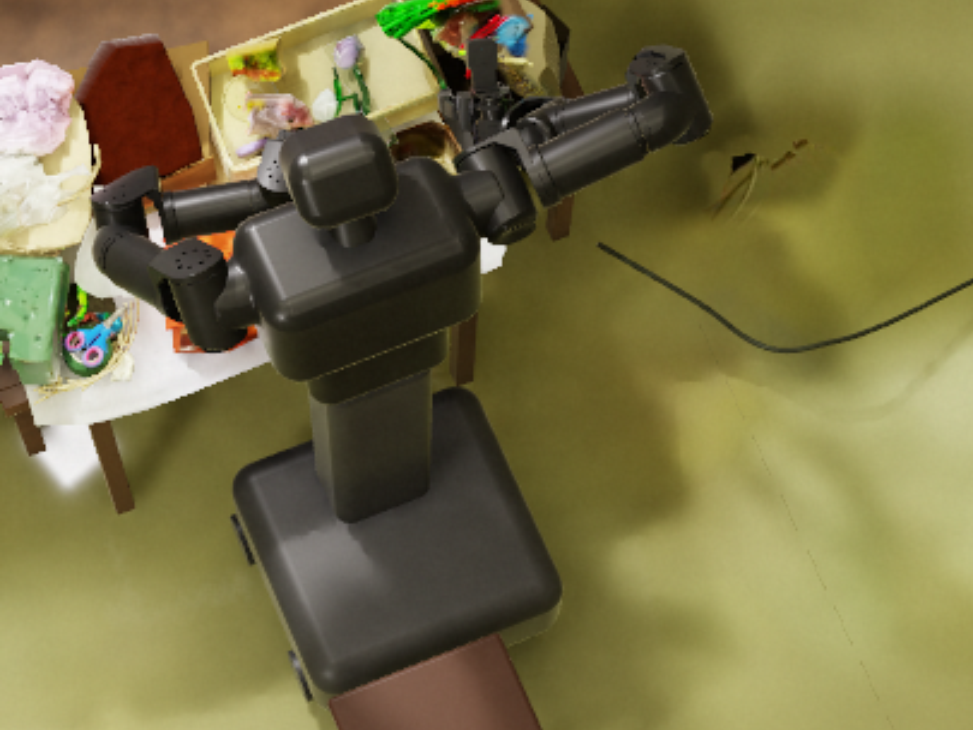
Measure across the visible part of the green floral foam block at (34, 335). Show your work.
Physical size ≈ 20.5 cm
Edge pixels: (34, 257), (34, 383)
Apparent size = 383 − 257 = 126 px
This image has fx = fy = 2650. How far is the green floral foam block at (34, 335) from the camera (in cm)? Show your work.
Distance from the camera = focal length × physical size / apparent size = 2650 × 20.5 / 126 = 431.2 cm
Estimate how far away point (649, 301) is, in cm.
511.8
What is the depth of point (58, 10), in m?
4.579
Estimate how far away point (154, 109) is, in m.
4.438
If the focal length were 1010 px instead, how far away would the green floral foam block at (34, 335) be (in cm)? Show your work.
Distance from the camera = focal length × physical size / apparent size = 1010 × 20.5 / 126 = 164.3 cm
